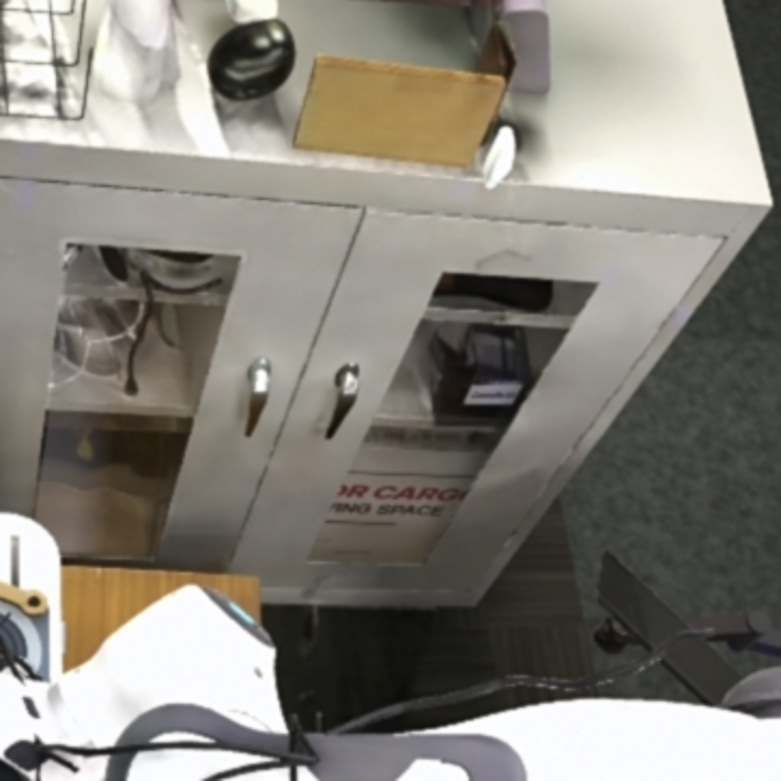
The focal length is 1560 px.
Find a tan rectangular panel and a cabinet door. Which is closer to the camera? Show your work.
Tan rectangular panel: at (394, 119), depth ≈ 158.1 cm
Cabinet door: at (487, 323), depth ≈ 190.0 cm
Comparison: 158.1 < 190.0
Closer: tan rectangular panel
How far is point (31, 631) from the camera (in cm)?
154.4
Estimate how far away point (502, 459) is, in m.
2.207
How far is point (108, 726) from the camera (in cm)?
105.8
